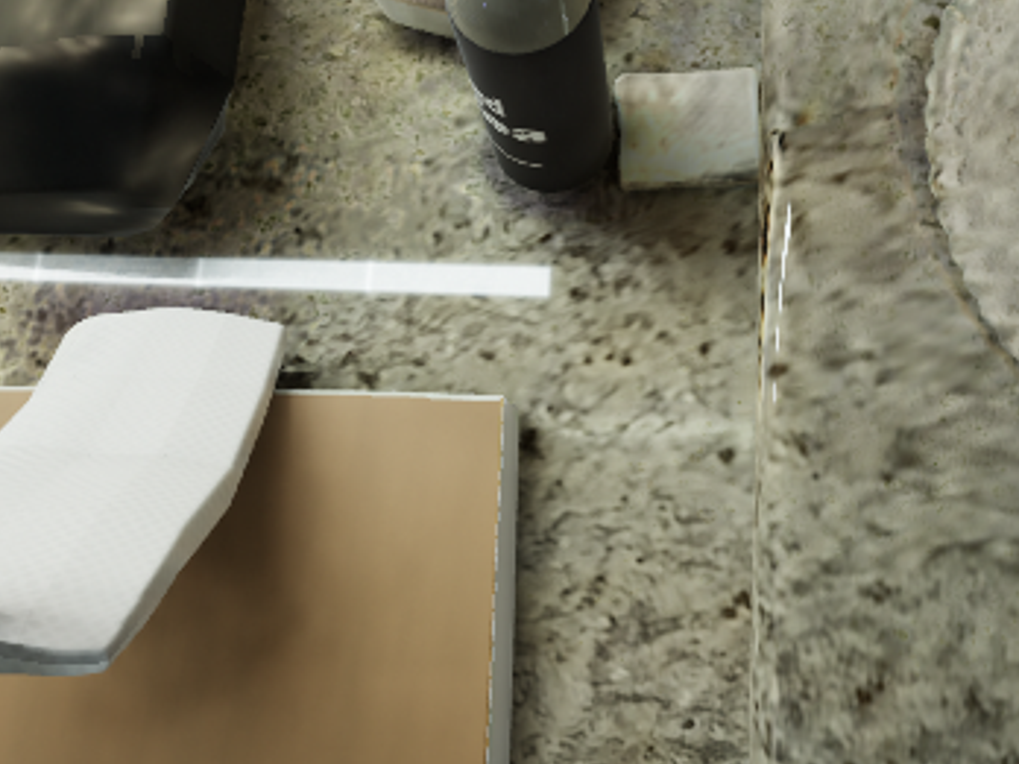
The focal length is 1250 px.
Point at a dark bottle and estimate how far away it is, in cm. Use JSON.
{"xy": [516, 51], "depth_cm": 57.0}
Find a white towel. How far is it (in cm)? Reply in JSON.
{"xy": [183, 379], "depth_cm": 62.7}
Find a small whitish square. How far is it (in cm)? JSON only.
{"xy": [657, 130], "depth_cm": 71.5}
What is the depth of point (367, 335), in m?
0.714
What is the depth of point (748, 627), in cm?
63.5
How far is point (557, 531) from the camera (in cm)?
66.4
